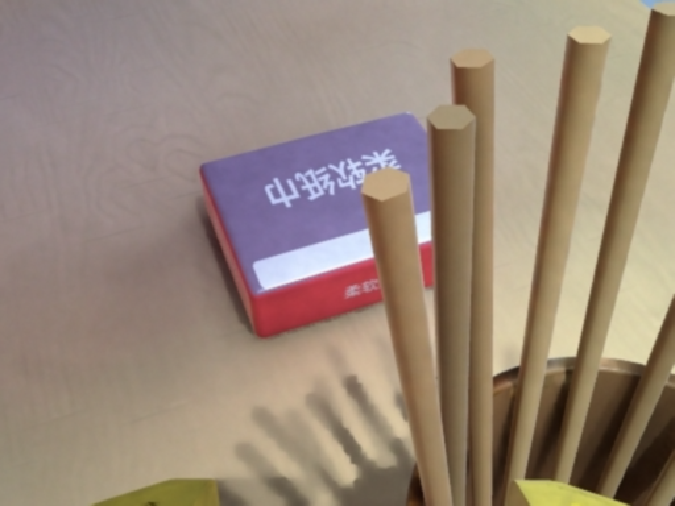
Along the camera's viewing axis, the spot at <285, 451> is 346 mm out.
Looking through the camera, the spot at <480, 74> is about 136 mm away.
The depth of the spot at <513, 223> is 439 mm.
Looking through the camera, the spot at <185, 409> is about 362 mm away.
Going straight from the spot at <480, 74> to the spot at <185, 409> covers 265 mm.
